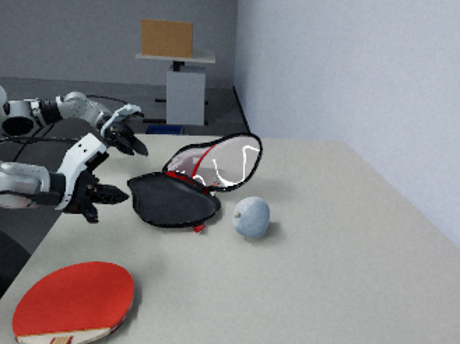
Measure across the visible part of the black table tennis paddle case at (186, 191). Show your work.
True span ≈ 32.4 cm
Endpoints: (141, 219), (262, 145)
Span in the image = sqrt((262 - 141)^2 + (219 - 145)^2) = 142 px
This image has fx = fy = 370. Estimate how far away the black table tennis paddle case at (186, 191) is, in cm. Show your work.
Distance from the camera = focal length * true span / span in the image = 370 * 32.4 / 142 = 84.4 cm
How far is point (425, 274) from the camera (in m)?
0.678
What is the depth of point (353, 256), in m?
0.712
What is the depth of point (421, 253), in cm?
74.1
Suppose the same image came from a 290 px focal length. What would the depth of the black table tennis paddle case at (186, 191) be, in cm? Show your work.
Distance from the camera = focal length * true span / span in the image = 290 * 32.4 / 142 = 66.2 cm
